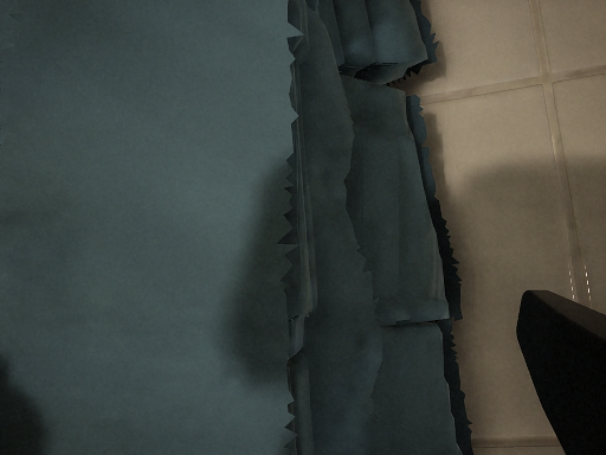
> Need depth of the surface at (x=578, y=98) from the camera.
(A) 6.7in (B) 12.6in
A
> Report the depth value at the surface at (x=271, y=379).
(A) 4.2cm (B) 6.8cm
B
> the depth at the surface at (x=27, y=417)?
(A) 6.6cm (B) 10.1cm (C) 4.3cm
A
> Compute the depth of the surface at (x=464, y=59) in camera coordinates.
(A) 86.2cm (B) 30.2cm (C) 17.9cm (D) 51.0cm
C
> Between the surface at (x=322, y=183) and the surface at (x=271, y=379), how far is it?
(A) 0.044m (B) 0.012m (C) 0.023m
A
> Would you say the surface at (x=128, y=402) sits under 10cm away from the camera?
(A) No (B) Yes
B
